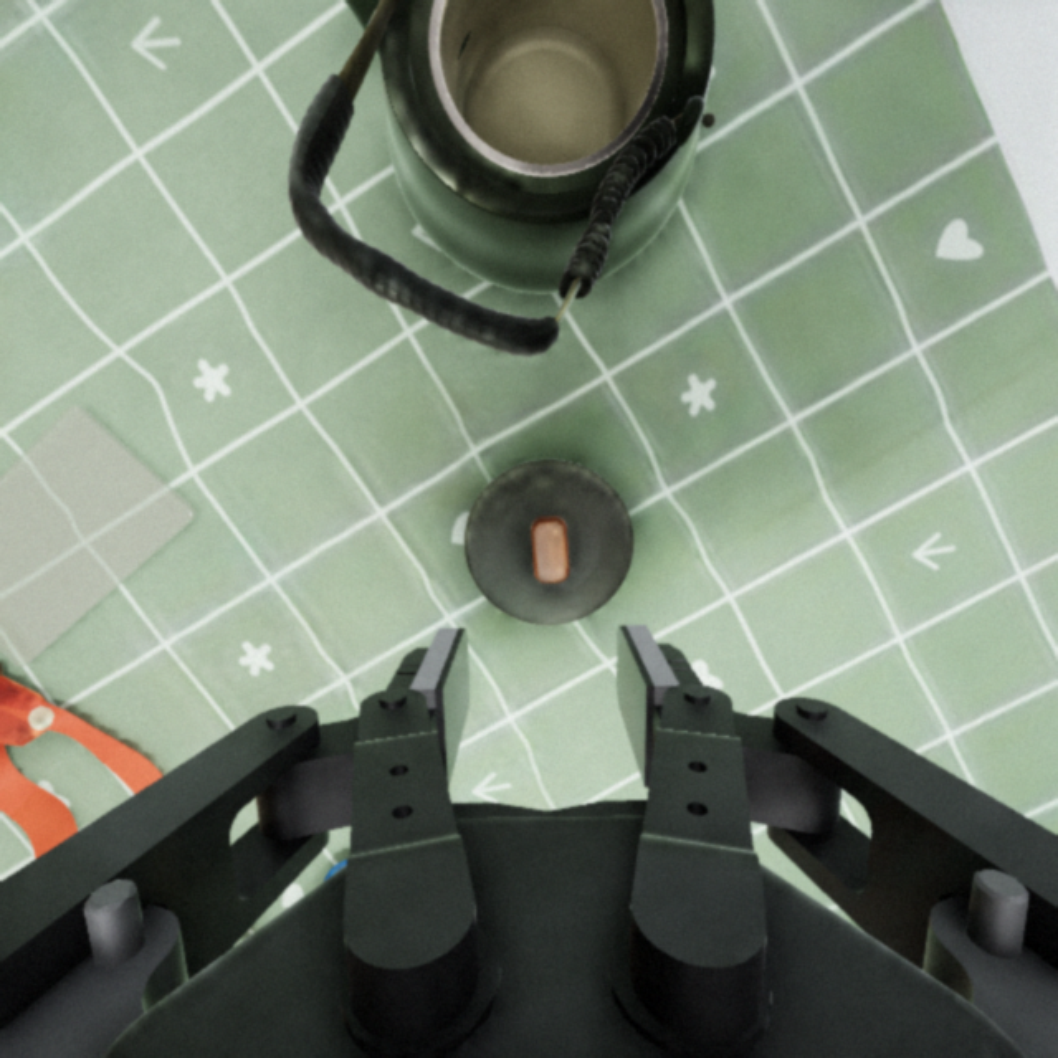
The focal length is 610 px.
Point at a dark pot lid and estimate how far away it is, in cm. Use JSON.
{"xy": [516, 559], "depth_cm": 21.2}
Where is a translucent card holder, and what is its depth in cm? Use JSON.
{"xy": [73, 500], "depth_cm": 22.1}
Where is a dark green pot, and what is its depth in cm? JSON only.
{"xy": [562, 238], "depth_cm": 15.9}
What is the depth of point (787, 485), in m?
0.222
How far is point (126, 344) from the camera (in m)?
0.214
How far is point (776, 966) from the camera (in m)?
0.060
